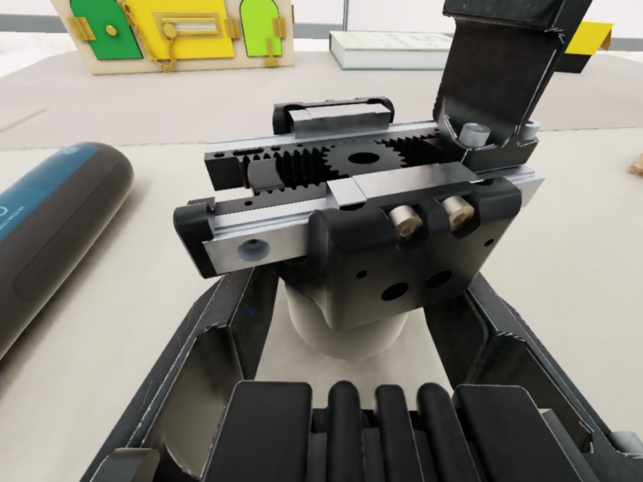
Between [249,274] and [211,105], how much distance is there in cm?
32.0

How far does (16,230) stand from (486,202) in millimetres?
175

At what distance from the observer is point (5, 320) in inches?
4.22

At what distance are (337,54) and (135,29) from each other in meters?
0.322

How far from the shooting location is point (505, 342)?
5.5 centimetres

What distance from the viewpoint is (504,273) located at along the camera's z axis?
14.5 centimetres

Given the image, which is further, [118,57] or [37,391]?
[118,57]

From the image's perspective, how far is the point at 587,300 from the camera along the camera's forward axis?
0.133 meters

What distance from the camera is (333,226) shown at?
0.037 meters

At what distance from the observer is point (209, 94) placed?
33.4 centimetres

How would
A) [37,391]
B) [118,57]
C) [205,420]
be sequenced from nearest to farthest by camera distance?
[205,420]
[37,391]
[118,57]

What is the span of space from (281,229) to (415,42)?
0.579m

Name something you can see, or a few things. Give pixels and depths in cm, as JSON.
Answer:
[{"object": "electric screwdriver", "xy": [11, 237], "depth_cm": 11.4}, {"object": "wooden toy lock box", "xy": [244, 11], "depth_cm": 36.4}]

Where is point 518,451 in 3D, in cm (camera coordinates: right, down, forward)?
(1.8, 1.8, 2.3)

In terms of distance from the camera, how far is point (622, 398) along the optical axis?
0.104 metres

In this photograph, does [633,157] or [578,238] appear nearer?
[578,238]

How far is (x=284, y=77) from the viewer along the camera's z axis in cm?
39.5

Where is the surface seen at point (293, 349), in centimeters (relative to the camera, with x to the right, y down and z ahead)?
(-1.2, 4.7, 11.9)
